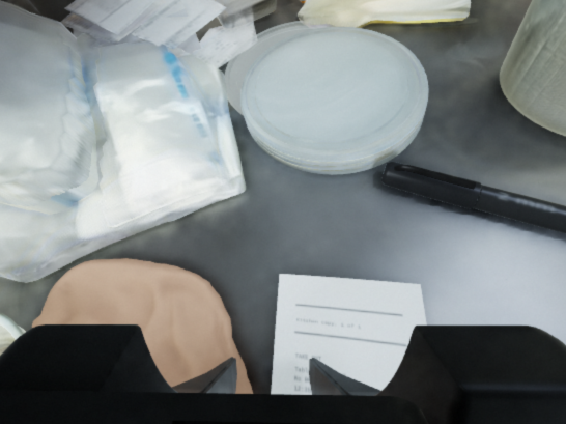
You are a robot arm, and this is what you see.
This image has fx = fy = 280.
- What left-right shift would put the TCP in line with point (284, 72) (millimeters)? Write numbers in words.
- Right eleven millimetres.
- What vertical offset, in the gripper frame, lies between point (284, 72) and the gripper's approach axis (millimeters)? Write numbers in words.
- Up one hundred forty-three millimetres.
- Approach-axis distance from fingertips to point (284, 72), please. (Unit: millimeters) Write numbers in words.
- One hundred fifty-two millimetres.
